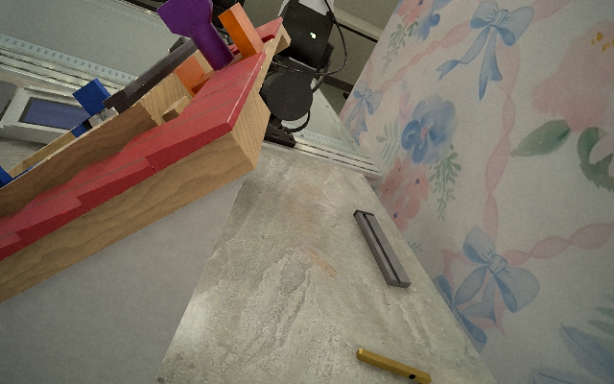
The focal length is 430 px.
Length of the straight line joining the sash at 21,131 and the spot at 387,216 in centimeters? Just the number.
55.8
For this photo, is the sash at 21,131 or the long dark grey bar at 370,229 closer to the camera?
sash
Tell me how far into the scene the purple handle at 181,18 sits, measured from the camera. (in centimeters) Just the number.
23.8
